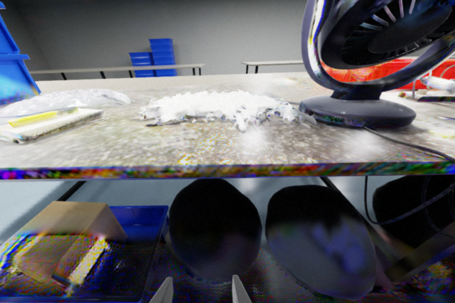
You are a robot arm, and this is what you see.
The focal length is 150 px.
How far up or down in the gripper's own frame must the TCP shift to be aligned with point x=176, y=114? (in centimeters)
up 11.4 cm
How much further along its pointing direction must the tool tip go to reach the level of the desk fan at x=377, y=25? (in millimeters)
about 208 mm
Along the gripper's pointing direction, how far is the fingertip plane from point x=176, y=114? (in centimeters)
about 25.8 cm
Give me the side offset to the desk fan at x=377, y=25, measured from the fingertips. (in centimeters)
right 26.2 cm
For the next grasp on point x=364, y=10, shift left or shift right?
right
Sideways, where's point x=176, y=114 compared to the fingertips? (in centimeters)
left 7.0 cm
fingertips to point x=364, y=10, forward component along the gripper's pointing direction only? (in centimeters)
about 18.6 cm
